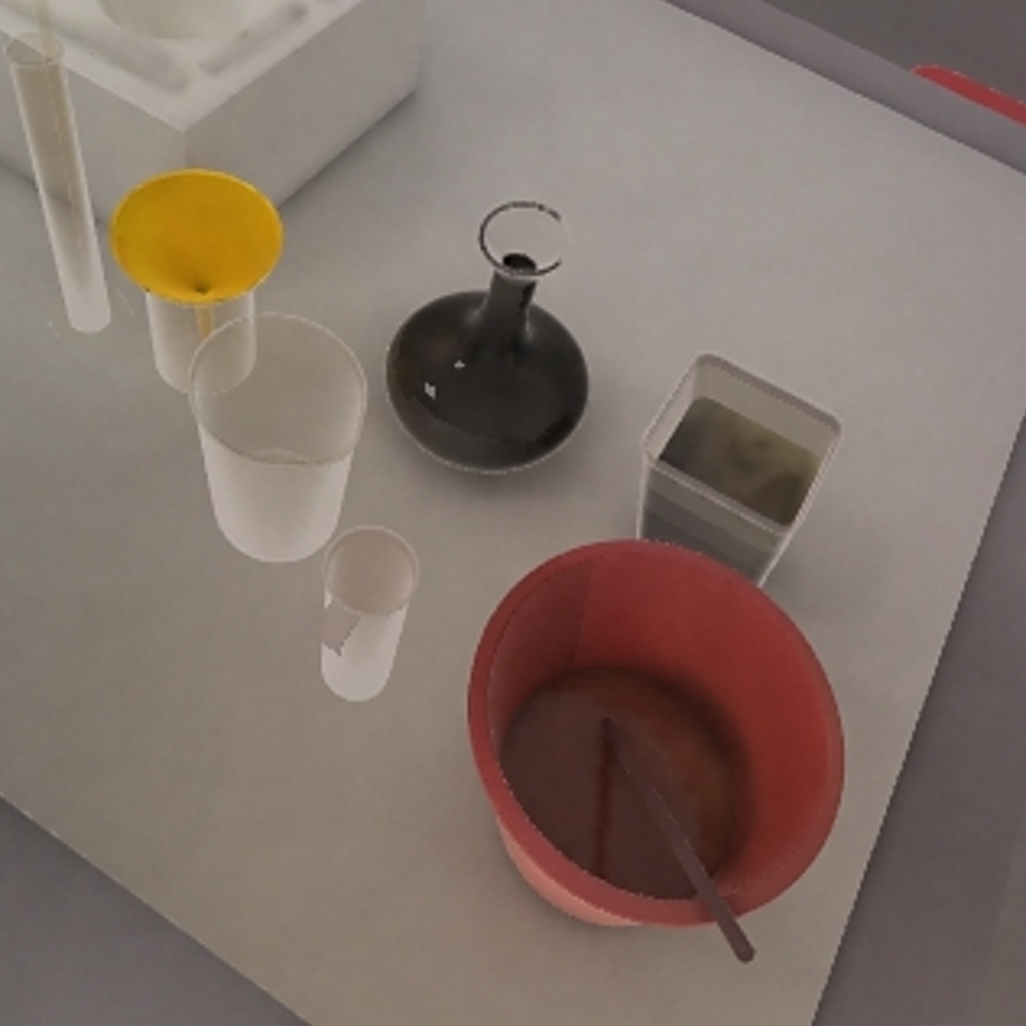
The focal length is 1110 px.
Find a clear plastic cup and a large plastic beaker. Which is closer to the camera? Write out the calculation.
Clear plastic cup: pixel (355, 670), depth ~ 66.6 cm
Large plastic beaker: pixel (271, 371), depth ~ 74.2 cm
Compare the depths: 66.6 < 74.2
Answer: clear plastic cup
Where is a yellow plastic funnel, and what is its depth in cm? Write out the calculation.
Position in the image: (222, 261)
Opposite edges: (111, 237), (281, 237)
Size in the image = 281 - 111 = 170 px
Real size ~ 11.3 cm
Depth = focal length * real size / size in the image = 1110 * 11.3 / 170 = 73.8 cm
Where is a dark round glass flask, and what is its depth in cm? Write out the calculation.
Position in the image: (504, 410)
Opposite edges: (386, 353), (567, 329)
Size in the image = sqrt((567 - 386)**2 + (353 - 329)**2) = 183 px
Real size ~ 13.7 cm
Depth = focal length * real size / size in the image = 1110 * 13.7 / 183 = 83.1 cm
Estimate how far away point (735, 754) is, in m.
0.683
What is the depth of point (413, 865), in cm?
65.7
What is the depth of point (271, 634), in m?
0.728
